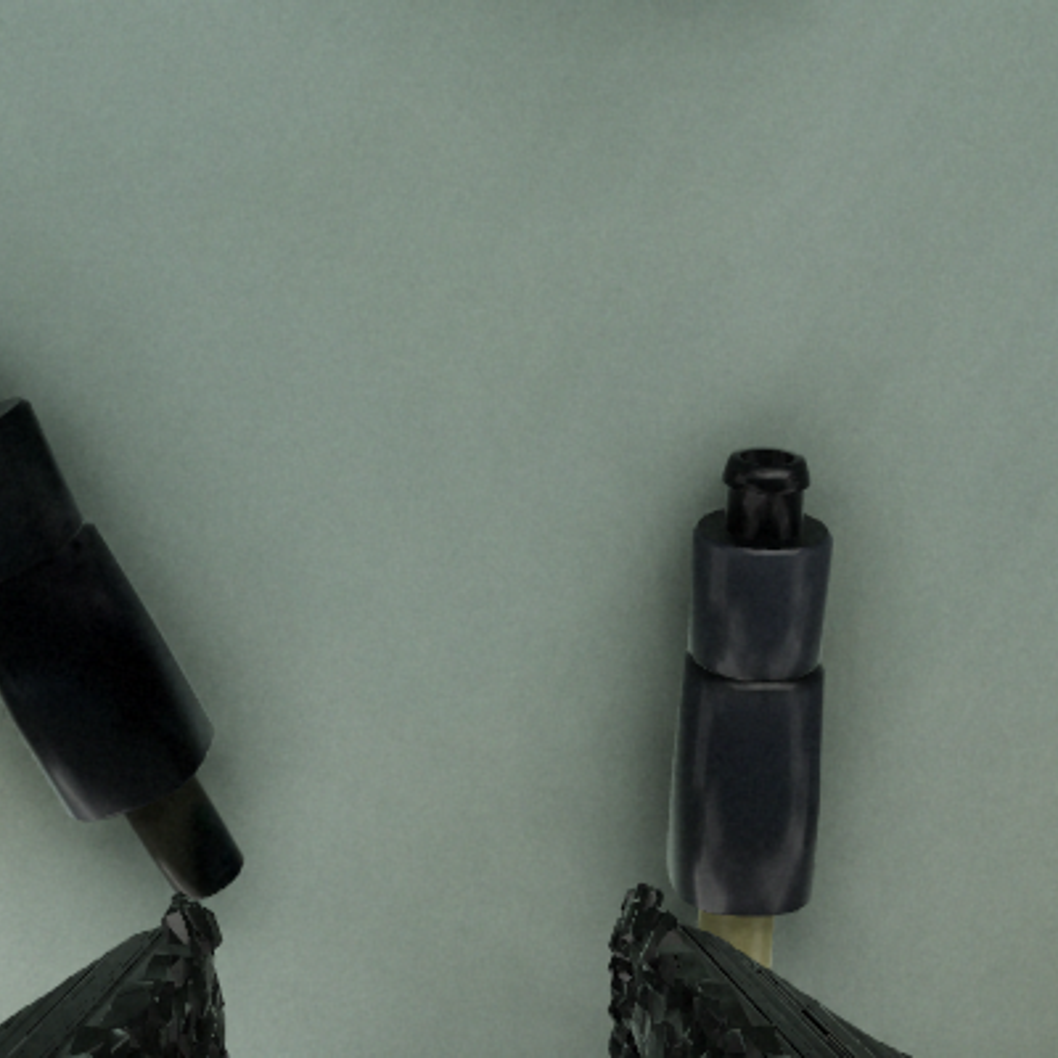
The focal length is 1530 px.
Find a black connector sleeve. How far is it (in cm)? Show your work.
Pixel: (752, 691)
Endpoints: (680, 701), (822, 710)
Size in the image = √((822 - 680)² + (710 - 701)²) = 142 px
Actual size ≈ 1.5 cm
Depth = focal length · actual size / size in the image = 1530 · 1.5 / 142 = 16.2 cm
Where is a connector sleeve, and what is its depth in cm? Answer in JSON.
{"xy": [46, 641], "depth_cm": 16.1}
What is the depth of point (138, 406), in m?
0.169
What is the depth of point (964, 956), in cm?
19.5
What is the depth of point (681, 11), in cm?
15.3
